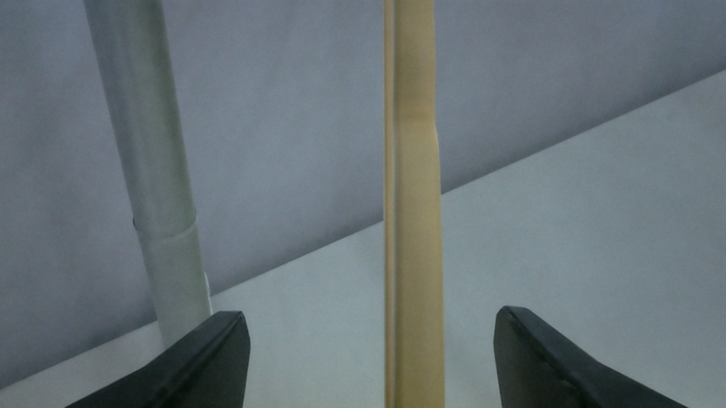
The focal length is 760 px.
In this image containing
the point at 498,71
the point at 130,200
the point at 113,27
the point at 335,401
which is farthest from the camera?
the point at 498,71

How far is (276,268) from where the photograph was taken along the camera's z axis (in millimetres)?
579

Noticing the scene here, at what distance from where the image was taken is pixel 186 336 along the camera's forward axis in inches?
4.97

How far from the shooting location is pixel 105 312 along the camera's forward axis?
0.556 meters

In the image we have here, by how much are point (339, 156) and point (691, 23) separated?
0.386 m

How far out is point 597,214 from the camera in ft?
2.023

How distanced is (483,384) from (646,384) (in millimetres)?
109

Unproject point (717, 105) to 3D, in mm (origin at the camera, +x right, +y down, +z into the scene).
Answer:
(335, -93, 716)

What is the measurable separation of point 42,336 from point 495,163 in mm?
407

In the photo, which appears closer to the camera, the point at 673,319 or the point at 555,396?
the point at 555,396

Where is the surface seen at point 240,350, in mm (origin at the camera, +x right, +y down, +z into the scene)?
(-23, 27, 141)

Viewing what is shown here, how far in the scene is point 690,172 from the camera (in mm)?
651

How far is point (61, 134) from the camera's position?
1.465ft

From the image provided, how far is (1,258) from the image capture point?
0.478 m

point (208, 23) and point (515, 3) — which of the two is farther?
point (515, 3)

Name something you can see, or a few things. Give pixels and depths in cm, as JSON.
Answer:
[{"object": "clothes rack", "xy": [183, 292], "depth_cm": 29.4}, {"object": "yellow hanger", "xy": [413, 137], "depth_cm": 8.7}]

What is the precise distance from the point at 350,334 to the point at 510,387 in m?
0.407

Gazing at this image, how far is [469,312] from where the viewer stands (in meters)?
0.549
